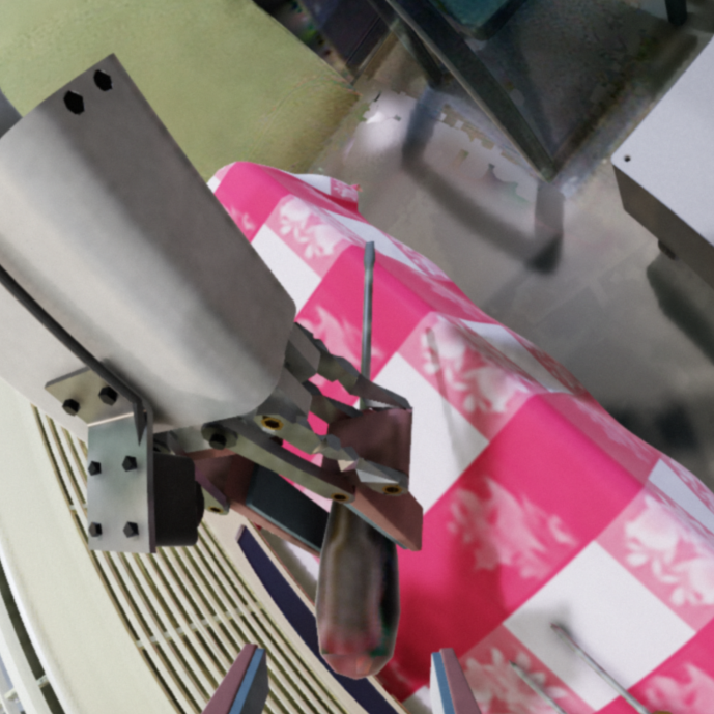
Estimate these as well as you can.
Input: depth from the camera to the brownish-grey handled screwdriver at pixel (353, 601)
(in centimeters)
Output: The brownish-grey handled screwdriver at pixel (353, 601) sits about 18.6 centimeters away.
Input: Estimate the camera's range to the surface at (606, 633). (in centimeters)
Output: About 28.0 centimeters.
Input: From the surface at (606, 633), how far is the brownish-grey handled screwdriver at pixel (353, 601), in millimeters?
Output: Close to 208 millimeters.
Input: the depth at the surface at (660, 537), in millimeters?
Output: About 271 millimeters.
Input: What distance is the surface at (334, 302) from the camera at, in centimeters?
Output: Its depth is about 42.5 centimeters.
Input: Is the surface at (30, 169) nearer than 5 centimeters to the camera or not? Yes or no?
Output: No
